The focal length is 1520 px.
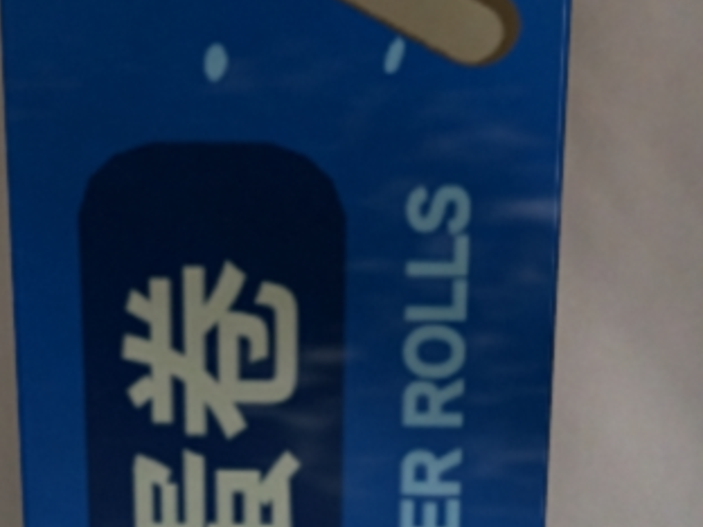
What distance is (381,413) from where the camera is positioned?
15.4 centimetres

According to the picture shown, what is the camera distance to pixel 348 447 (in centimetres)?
15.5

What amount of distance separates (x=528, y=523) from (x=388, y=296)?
0.028 meters

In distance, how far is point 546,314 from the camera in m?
0.151

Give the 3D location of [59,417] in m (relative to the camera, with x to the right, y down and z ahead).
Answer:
(-0.030, 0.016, 0.154)

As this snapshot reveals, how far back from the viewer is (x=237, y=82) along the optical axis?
0.144 metres

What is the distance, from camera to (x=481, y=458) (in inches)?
6.14

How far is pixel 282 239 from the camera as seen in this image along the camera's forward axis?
149 millimetres

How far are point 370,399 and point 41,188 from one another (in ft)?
0.128

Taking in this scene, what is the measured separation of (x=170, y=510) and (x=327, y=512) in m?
0.016

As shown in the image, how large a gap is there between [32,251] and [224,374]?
23 millimetres

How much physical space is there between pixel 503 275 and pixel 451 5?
0.027 meters

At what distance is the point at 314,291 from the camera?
0.150 metres

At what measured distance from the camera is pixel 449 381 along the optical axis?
0.503 ft

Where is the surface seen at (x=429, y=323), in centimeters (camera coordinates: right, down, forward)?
(0.8, 0.6, 15.1)

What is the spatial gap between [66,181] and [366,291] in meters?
0.031

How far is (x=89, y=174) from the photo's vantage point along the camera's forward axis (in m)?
0.146

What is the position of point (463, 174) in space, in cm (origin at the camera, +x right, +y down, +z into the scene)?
(1.1, -0.9, 14.7)
